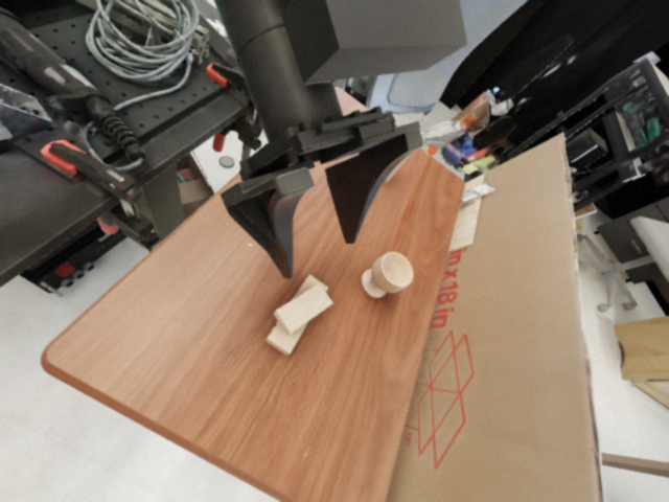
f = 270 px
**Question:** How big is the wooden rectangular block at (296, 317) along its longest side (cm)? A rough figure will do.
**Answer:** 6 cm

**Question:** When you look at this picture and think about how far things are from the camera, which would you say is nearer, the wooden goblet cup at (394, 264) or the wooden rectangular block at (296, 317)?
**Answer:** The wooden rectangular block

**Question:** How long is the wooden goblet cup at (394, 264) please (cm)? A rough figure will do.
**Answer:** 7 cm

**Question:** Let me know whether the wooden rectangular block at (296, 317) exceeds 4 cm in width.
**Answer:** No

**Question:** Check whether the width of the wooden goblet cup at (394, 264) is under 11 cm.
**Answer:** Yes

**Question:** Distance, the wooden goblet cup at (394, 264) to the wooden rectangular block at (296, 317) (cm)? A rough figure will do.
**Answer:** 15 cm

